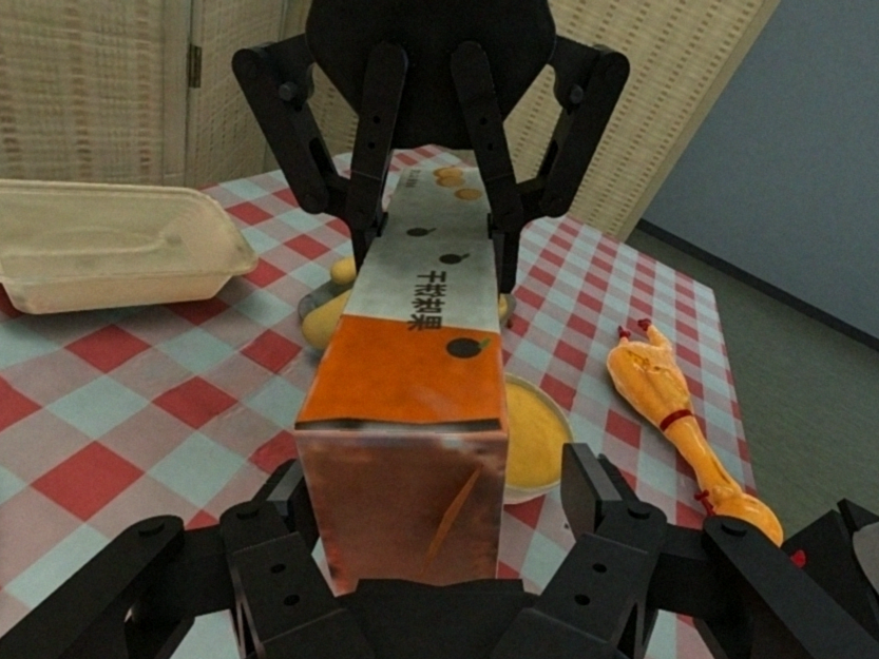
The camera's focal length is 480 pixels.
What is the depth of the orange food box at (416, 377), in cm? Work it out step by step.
True size ≈ 5.0 cm
Edges: (310, 386), (504, 370)
Size in pixels = √((504 − 310)² + (386 − 370)²) = 195 px
Depth = focal length × true size ÷ size in pixels = 480 × 5.0 ÷ 195 = 12.3 cm
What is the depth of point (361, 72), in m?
0.165
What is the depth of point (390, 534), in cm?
13.0
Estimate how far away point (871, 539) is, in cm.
49.1
